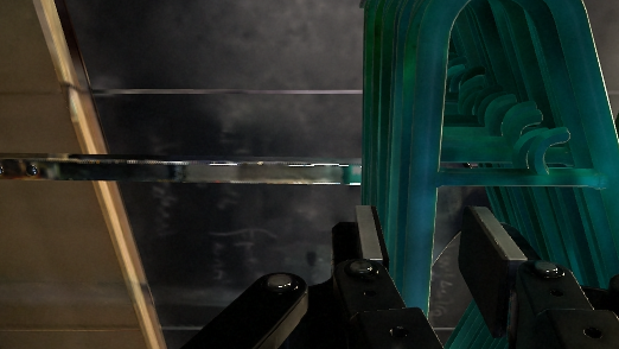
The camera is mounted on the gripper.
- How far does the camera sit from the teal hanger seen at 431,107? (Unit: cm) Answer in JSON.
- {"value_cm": 14.8}
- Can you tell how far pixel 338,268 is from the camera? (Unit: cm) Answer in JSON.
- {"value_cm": 12.1}
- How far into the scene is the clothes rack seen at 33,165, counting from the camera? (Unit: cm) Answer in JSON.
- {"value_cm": 61.2}
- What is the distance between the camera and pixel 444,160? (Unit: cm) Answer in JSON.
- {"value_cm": 17.7}
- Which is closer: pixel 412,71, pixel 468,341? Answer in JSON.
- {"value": "pixel 412,71"}
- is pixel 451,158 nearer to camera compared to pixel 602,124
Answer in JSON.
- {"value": false}
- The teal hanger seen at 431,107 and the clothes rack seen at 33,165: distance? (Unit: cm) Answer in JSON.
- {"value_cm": 57.5}
